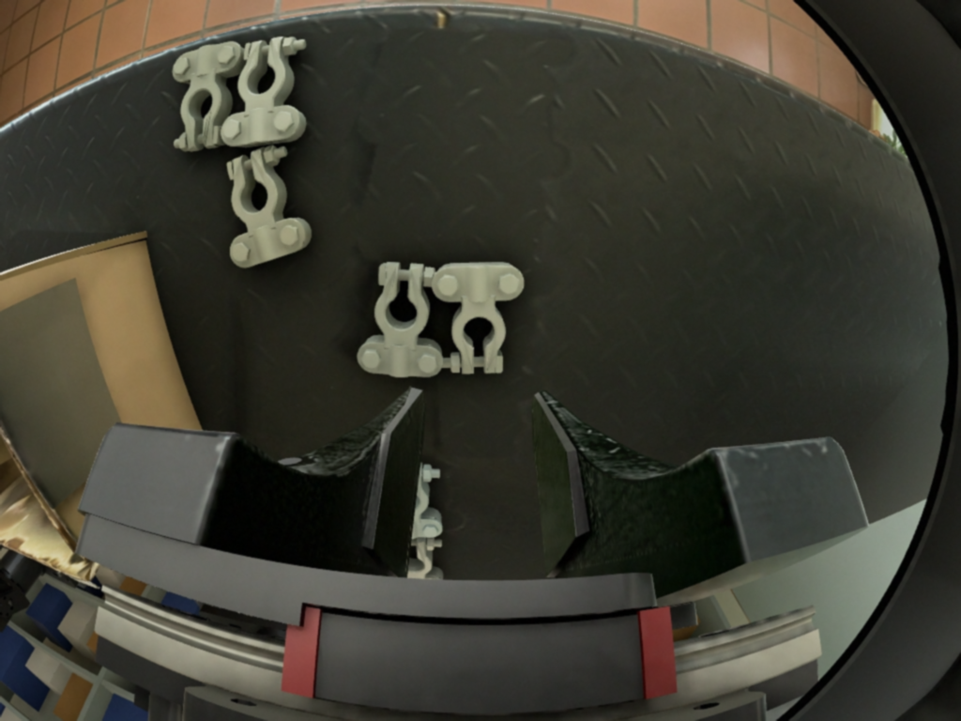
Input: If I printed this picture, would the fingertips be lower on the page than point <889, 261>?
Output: Yes.
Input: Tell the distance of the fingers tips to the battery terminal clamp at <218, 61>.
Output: About 8.6 inches.
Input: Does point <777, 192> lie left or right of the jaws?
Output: Pretty sure it's right.
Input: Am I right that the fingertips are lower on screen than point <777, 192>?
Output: Yes.
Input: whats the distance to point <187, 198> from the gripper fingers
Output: That's about 8.3 inches.
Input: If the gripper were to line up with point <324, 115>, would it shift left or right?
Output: Pretty sure it's left.
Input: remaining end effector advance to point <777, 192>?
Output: That'd be 5.3 inches.
